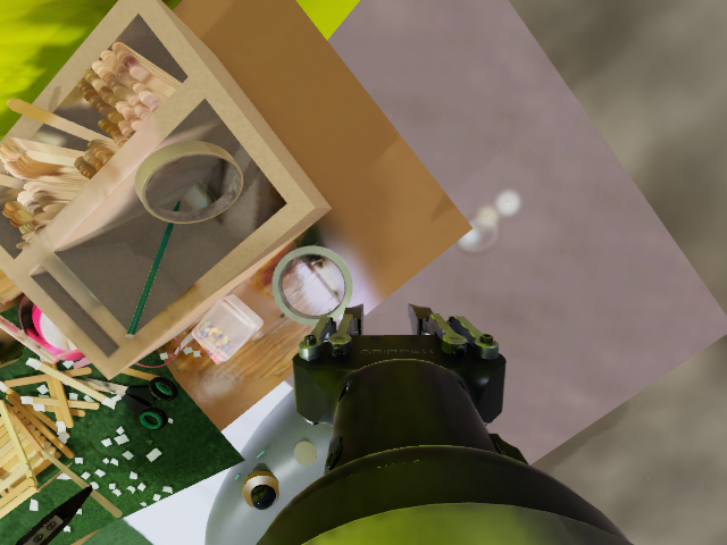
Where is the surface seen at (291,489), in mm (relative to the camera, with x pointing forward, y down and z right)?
(446, 355, -118)

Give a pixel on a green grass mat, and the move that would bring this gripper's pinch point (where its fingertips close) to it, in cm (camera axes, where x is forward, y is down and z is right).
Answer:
(210,453), offset (13.8, 21.9, -22.8)

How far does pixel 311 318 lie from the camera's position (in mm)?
331

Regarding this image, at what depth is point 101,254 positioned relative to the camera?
10.60 inches

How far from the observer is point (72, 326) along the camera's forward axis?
0.244 metres

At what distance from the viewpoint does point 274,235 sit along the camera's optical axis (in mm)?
227

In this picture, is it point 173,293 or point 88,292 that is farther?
point 173,293

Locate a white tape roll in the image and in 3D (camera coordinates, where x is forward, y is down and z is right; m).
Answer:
(286, 307), at (0.329, 0.042, -0.093)

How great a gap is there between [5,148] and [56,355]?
0.842ft

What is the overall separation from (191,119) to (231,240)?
12.8cm

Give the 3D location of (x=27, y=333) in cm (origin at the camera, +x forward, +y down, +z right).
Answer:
(32.5, 7.2, -39.8)

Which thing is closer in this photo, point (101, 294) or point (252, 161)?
point (101, 294)

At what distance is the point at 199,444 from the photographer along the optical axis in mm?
373

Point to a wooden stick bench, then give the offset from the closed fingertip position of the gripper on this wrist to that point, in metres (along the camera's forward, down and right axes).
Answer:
(33,441), offset (0.127, 0.194, -0.457)

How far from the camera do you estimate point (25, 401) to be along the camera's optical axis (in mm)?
360

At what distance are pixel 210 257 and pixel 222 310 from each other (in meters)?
0.063

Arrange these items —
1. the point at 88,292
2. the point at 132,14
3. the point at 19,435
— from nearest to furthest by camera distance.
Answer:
the point at 132,14 → the point at 88,292 → the point at 19,435

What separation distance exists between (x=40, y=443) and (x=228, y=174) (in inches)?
17.85

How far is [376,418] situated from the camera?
0.067m

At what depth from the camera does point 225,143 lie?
280 millimetres
